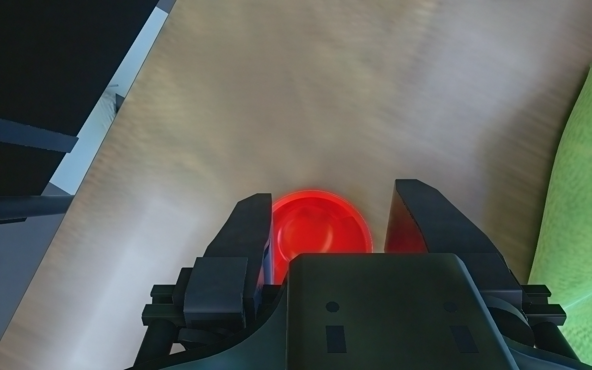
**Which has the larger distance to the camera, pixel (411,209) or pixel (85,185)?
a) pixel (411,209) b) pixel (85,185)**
b

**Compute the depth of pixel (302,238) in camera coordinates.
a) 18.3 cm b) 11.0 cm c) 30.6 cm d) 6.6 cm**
a

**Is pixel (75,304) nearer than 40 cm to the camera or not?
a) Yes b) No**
a

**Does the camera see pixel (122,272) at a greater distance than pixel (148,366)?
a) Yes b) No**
a

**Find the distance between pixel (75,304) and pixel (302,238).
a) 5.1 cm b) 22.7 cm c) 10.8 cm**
c

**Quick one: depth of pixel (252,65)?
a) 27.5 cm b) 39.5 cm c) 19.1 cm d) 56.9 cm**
c

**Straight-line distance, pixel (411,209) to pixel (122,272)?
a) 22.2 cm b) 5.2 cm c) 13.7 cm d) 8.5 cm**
c

